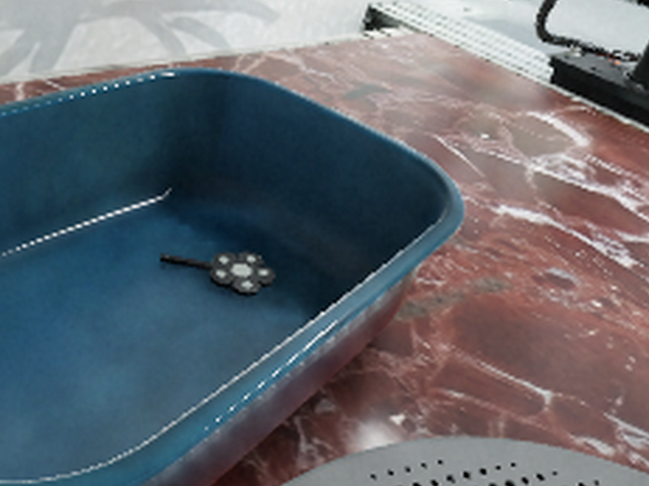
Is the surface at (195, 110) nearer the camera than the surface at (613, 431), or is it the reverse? The surface at (613, 431).
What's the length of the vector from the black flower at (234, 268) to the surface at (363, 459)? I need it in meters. 0.160 m.
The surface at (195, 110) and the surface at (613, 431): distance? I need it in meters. 0.241 m.
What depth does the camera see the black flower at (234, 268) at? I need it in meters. 0.293 m.
